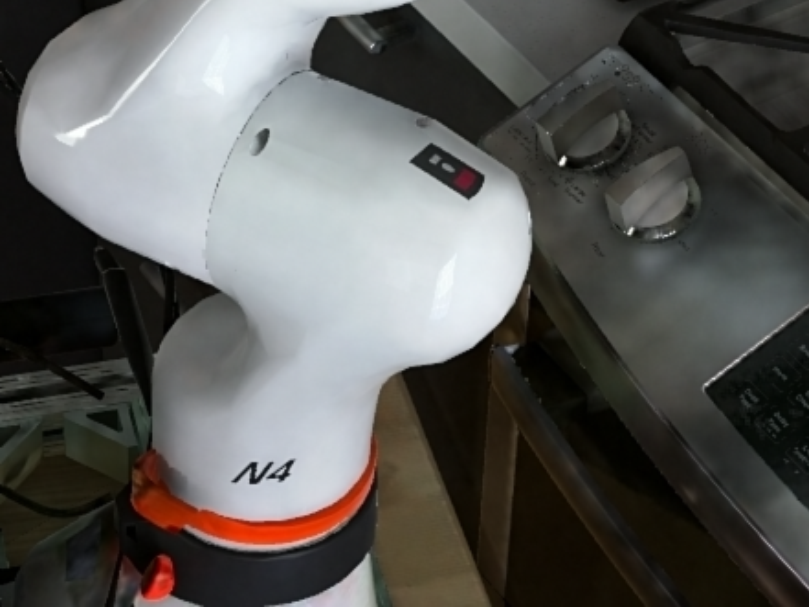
> How much is the width of the range knob @ (642, 213)? Reply in plain English.
Side to side, the width of the range knob @ (642, 213) is about 0.05 metres.
